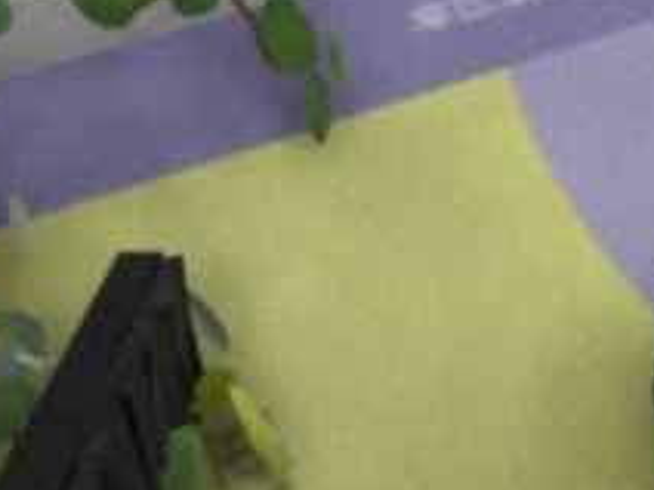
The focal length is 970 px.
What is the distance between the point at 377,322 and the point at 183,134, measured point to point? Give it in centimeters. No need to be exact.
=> roughly 6 cm
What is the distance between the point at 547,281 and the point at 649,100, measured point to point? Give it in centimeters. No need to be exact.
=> roughly 5 cm
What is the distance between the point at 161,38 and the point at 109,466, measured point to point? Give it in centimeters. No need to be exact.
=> roughly 12 cm
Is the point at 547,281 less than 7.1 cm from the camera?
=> no
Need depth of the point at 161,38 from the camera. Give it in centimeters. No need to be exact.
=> roughly 21 cm
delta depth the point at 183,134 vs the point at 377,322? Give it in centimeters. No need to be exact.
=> roughly 3 cm
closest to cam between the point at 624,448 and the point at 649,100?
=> the point at 624,448
